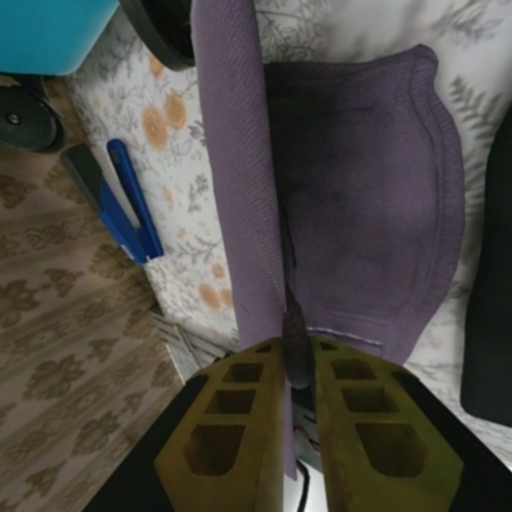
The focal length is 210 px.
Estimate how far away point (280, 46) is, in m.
0.129
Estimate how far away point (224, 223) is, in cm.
11.3
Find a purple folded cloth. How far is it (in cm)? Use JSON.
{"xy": [384, 234], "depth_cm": 13.0}
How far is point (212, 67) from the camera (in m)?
0.071
